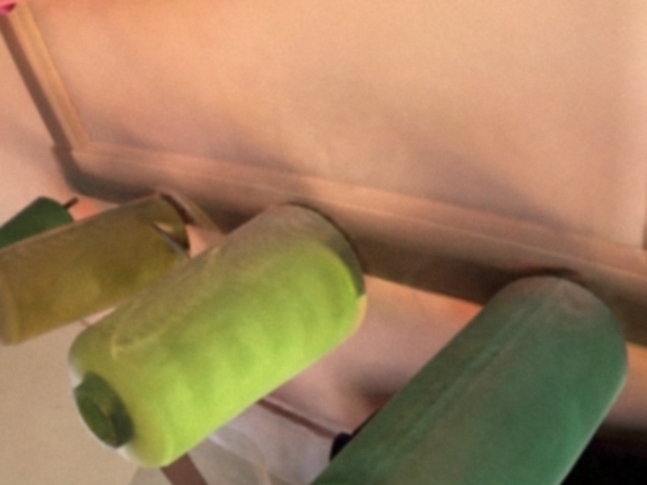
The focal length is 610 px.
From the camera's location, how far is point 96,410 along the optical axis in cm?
20.1

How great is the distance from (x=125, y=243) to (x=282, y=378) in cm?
11.5

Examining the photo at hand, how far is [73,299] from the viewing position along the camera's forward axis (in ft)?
0.875

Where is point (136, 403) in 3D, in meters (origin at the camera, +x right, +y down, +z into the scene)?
(-0.059, 0.049, 0.181)

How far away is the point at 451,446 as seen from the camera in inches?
4.90

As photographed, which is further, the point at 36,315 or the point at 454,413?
the point at 36,315

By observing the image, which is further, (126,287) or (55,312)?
(126,287)

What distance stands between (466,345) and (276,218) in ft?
0.380

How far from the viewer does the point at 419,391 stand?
146 millimetres

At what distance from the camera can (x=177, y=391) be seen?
0.605 feet

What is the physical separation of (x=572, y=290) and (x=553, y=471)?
0.220 feet

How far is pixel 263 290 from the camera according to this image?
220 millimetres

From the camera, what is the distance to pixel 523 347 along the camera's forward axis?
15.6cm

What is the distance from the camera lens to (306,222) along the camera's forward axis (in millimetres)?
252

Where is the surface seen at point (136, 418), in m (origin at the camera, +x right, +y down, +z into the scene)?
(-0.061, 0.055, 0.184)

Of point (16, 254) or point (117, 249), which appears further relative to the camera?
point (117, 249)

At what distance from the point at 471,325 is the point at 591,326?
0.037m
